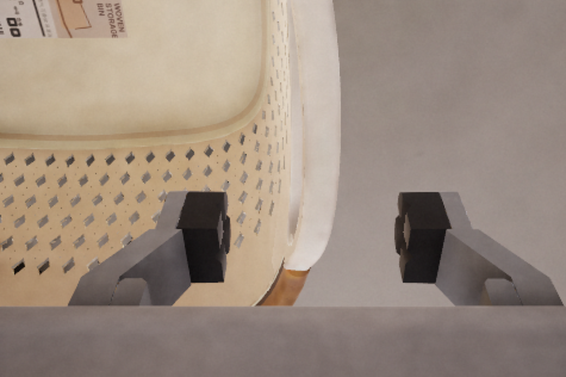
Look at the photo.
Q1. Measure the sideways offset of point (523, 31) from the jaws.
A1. Right 12 cm.

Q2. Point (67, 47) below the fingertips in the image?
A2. No.

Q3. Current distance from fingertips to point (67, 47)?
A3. Approximately 22 cm.

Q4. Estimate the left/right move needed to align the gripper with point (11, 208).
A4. Left 17 cm.

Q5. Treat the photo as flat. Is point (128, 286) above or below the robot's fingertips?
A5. Below.

